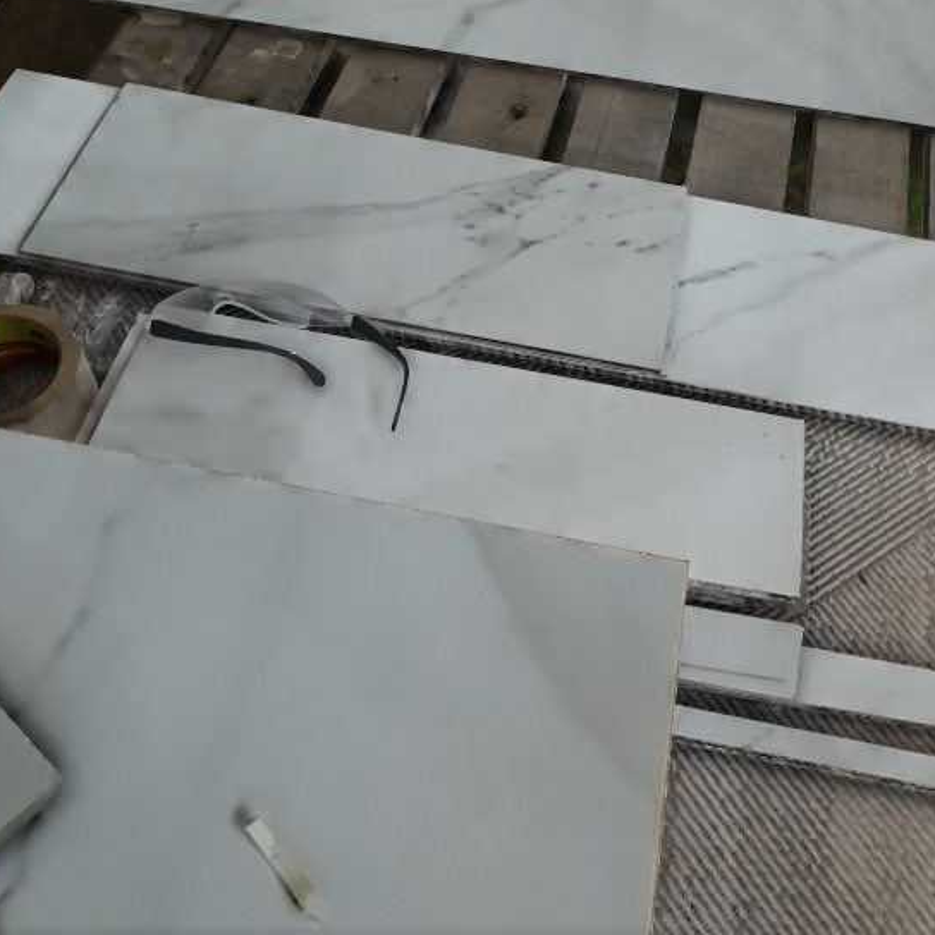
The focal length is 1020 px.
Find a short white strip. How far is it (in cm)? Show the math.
Location: (765, 647)
Edges: (732, 695), (745, 615)
Span in pixels = √((745 - 732)² + (695 - 615)²) = 81 px
Physical span ≈ 5.2 cm
Depth = focal length × physical span / span in pixels = 1020 × 5.2 / 81 = 65.5 cm
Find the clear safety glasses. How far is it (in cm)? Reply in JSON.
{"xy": [179, 315], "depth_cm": 69.8}
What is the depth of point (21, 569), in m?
0.350
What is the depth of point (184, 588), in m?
0.352
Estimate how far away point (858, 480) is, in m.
0.743
